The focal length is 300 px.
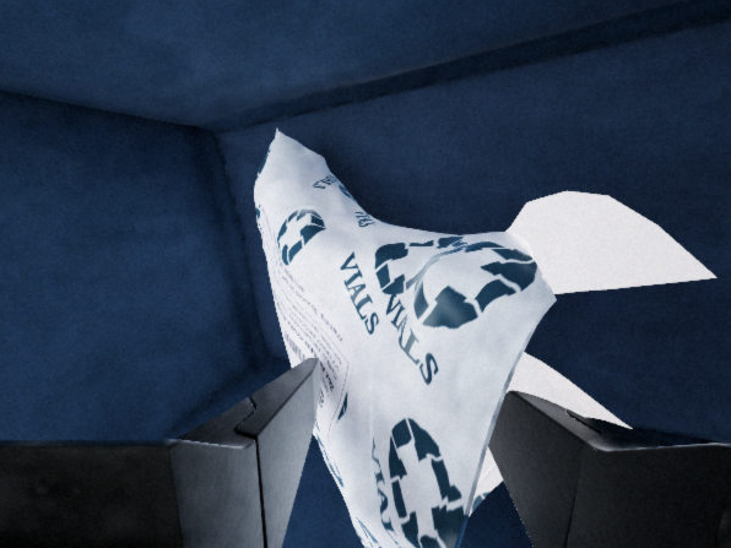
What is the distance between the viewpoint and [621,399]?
16.8 cm

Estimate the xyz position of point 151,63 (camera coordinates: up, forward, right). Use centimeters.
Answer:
(9.1, 13.0, -9.3)

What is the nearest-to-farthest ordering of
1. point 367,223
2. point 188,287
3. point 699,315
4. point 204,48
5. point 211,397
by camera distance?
point 367,223, point 204,48, point 699,315, point 188,287, point 211,397

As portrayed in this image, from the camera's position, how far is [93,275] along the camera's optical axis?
173 mm

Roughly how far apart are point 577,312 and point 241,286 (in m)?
0.24

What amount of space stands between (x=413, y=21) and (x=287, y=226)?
0.283 feet

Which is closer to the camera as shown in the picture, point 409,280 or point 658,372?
point 409,280

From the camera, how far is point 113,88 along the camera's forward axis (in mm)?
150

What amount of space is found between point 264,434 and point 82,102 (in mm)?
209

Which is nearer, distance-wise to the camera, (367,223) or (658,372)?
(367,223)

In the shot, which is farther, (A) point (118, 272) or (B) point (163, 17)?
(A) point (118, 272)

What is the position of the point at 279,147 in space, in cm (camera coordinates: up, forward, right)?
(6.4, 15.3, -4.4)

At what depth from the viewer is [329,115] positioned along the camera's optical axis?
0.19 meters

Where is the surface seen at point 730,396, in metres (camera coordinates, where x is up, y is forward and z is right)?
(-0.058, 0.146, 0.173)

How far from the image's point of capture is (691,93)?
0.12 metres

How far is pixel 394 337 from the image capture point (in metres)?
0.06

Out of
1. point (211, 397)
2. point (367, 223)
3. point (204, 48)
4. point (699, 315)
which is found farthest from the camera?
point (211, 397)

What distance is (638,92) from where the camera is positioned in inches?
5.05

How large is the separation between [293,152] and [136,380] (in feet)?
0.58

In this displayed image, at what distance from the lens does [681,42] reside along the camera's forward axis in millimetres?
118

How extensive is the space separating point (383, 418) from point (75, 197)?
0.669ft

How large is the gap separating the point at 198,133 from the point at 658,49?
10.40 inches

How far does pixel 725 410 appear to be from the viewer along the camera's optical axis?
0.15 metres
